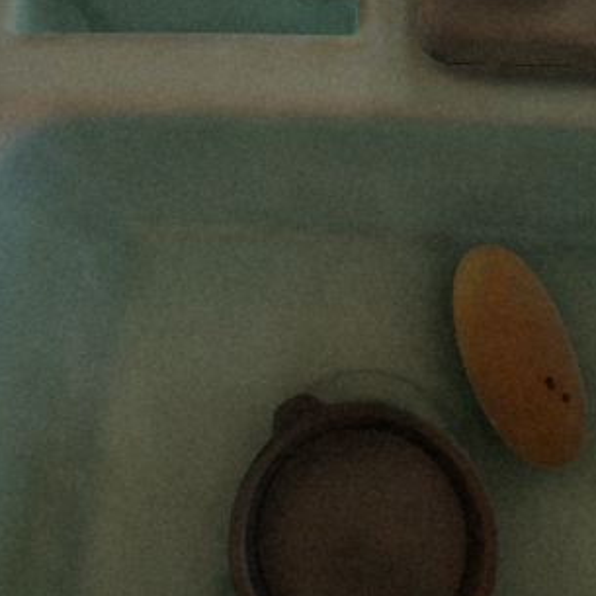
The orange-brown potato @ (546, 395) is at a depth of 6 inches.
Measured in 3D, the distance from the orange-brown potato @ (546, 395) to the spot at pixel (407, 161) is 3 inches.
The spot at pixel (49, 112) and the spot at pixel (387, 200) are 4 inches apart.
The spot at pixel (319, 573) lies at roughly 5 inches from the camera.
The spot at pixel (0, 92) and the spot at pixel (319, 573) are 6 inches apart.
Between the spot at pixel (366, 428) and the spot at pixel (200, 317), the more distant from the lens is the spot at pixel (200, 317).
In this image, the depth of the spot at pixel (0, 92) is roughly 6 inches.
